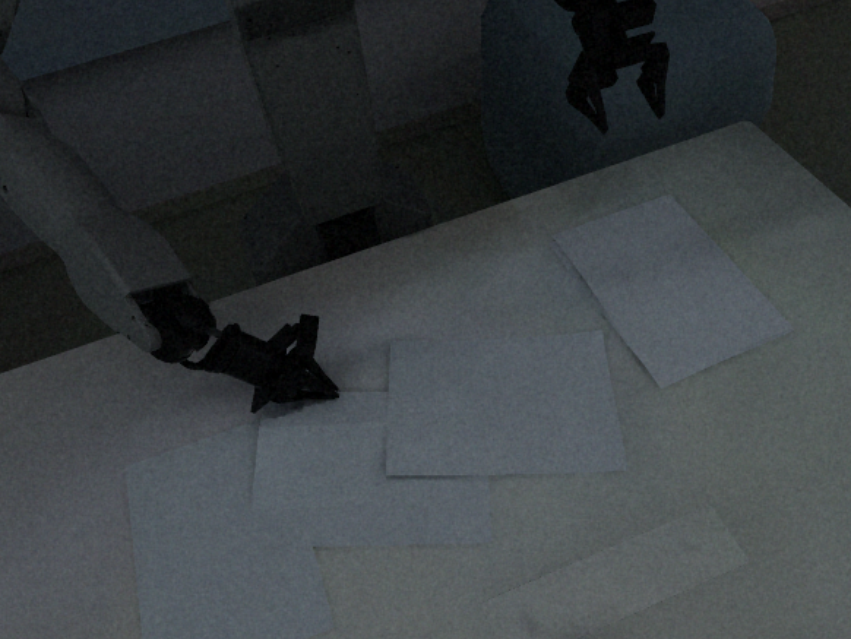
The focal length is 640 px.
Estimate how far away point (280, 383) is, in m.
0.766
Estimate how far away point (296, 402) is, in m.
0.861
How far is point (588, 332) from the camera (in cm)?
89.0
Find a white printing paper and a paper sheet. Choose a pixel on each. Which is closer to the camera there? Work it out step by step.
White printing paper: pixel (195, 632), depth ≈ 72.1 cm
Paper sheet: pixel (320, 439), depth ≈ 82.6 cm
Compare the depths: 72.1 < 82.6
Answer: white printing paper
